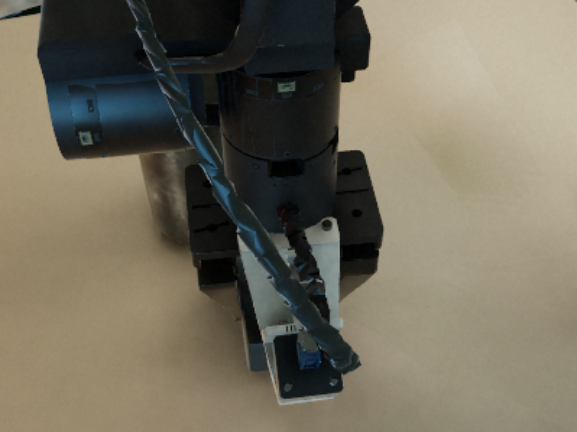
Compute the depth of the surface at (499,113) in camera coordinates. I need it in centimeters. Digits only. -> 65.9
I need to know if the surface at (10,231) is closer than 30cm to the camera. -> no
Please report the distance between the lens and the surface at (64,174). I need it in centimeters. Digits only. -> 62.1
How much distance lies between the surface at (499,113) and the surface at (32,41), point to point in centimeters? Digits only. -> 39.7
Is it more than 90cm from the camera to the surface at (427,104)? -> no
